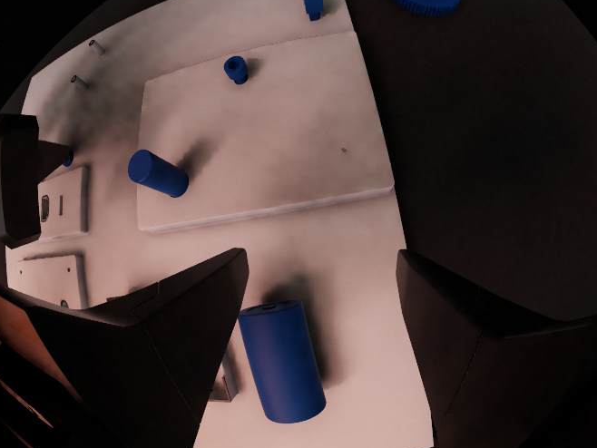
how should the end effector move to reach the blue rod at column 158, row 171, relative to itself
I need it in m.
Left: 0.079 m / up: 0.025 m / forward: 0.033 m
how should the end effector move to reach the blue rectangular plug at column 314, row 9, relative to itself
I need it in m.
Left: 0.011 m / up: 0.121 m / forward: 0.117 m
how should the end effector move to reach the small blue bolt at column 233, row 64, relative to itself
I need it in m.
Left: 0.055 m / up: 0.078 m / forward: 0.082 m
how should the end effector move to reach pixel column 395, row 364, relative to itself
I need it in m.
Right: 0.037 m / down: 0.081 m / forward: 0.023 m
After a 0.092 m push forward along its pointing axis, is the end effector still shy of pixel column 250, row 244?
No
Estimate how far pixel column 250, row 244 sits to the left or right of the gripper tips. I need it in m.
Left: 0.043 m
